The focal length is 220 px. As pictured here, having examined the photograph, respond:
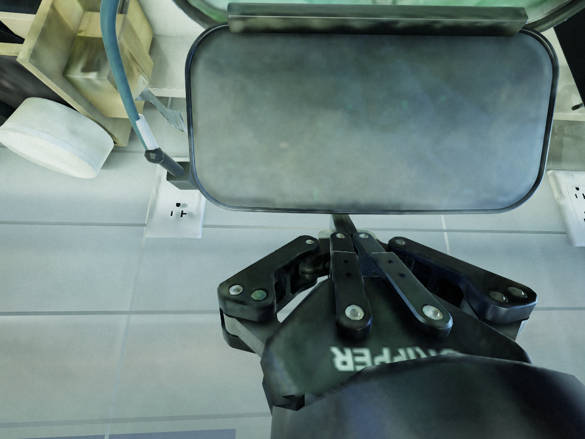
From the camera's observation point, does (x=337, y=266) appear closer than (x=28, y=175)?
Yes

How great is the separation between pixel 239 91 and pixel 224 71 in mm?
15

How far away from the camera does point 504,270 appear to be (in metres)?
0.299

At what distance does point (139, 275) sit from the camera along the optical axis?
276mm

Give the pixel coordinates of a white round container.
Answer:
(69,139)

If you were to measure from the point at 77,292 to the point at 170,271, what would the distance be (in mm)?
103

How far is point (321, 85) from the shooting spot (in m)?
0.140

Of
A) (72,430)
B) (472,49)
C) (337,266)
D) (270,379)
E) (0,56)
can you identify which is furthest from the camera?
(72,430)

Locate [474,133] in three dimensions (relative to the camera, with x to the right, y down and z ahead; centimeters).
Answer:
(12.0, -5.7, 14.2)

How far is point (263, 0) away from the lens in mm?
146

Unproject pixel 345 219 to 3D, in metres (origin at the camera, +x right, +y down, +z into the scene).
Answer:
(0.037, 0.000, 0.150)

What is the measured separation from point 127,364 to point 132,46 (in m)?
0.344

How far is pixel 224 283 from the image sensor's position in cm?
9.0

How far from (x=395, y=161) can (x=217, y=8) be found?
0.500 feet

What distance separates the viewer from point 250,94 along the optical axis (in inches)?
5.58

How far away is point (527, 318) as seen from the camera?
84mm

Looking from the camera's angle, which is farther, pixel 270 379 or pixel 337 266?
pixel 337 266

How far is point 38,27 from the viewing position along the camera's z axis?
0.187m
